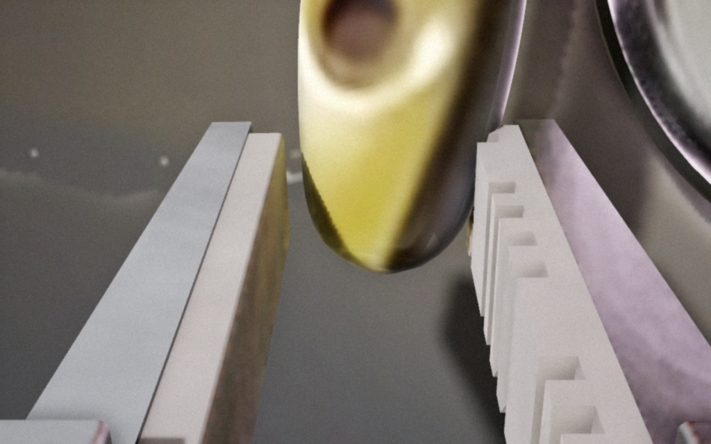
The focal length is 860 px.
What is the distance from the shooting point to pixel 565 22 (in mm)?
125

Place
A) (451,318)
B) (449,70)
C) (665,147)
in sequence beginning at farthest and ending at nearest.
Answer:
(451,318) > (665,147) > (449,70)

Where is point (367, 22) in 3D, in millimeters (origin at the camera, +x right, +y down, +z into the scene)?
(1, -17, 72)

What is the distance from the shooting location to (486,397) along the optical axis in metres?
0.133

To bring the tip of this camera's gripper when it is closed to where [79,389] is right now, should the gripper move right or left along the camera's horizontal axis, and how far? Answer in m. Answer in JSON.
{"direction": "left", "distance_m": 0.016}

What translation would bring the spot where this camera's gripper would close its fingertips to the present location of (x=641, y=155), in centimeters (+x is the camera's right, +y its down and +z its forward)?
(3.9, -0.6, 4.6)

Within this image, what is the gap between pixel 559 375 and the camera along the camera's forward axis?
0.045 metres

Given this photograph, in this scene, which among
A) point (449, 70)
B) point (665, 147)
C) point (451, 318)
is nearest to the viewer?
point (449, 70)

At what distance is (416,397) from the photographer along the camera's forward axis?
135 mm

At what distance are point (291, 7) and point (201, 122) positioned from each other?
23mm

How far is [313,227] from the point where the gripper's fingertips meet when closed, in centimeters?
5.8

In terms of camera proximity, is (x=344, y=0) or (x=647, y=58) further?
(x=647, y=58)

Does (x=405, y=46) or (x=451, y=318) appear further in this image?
(x=451, y=318)

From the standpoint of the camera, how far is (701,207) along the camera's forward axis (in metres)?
0.124

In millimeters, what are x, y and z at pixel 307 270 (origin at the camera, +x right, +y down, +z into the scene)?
(-8, 8, 137)

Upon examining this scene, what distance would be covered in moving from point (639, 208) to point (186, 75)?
0.239ft

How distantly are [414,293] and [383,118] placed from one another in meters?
0.065

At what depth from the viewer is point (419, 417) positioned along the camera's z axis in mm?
136

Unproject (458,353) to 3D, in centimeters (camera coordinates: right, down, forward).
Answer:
(1.6, 2.0, 13.3)

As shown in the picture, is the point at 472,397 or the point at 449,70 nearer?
the point at 449,70

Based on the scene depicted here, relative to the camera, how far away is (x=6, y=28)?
0.468 feet

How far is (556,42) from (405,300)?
45mm

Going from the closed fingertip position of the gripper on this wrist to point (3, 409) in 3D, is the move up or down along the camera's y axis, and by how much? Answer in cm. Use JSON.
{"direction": "down", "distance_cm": 3.6}

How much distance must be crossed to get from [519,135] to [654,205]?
0.198 ft

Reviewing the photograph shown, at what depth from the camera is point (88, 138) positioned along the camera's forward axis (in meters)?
0.142

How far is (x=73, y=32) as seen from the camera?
0.140 meters
